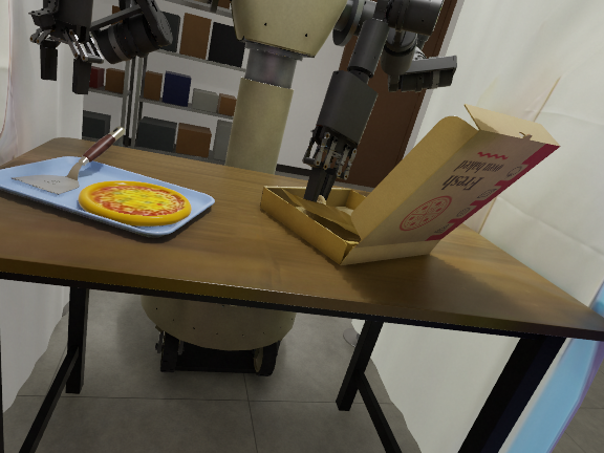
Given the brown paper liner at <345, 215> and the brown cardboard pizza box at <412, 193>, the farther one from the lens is the brown paper liner.
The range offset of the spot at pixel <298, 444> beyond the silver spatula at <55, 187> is 22.7 in.
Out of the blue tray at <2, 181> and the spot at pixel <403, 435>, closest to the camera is the blue tray at <2, 181>.
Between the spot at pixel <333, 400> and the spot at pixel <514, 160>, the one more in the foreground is the spot at pixel <514, 160>.
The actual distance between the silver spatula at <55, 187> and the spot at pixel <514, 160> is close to 27.2 in.
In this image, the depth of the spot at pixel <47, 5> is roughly 24.1 in.
